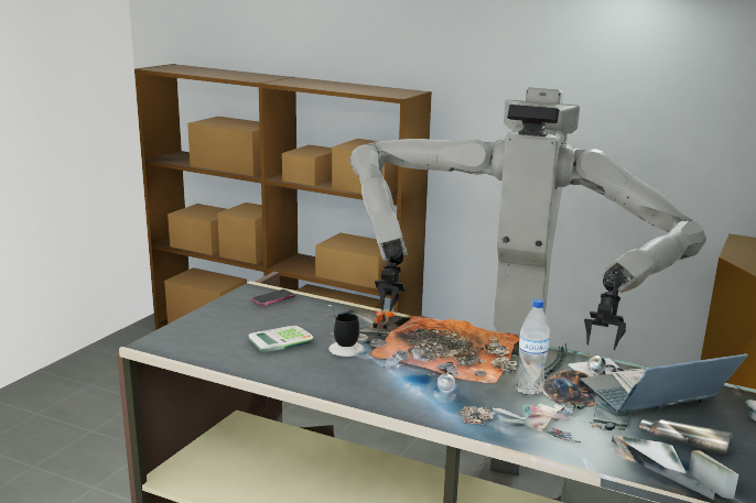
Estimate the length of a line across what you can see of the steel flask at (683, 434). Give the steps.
Real size ≈ 24.1 cm
Edge pixels: (638, 426), (730, 444)
Size in the image = √((730 - 638)² + (444 - 426)²) = 94 px
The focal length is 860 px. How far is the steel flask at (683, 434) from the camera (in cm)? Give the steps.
Depth = focal length · real size / size in the image = 860 · 24.1 / 94 = 220.5 cm
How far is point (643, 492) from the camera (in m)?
2.096
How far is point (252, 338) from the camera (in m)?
2.762
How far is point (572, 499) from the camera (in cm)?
387.8
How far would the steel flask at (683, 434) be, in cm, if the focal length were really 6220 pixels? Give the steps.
Depth = focal length · real size / size in the image = 6220 · 24.1 / 94 = 1594.7 cm
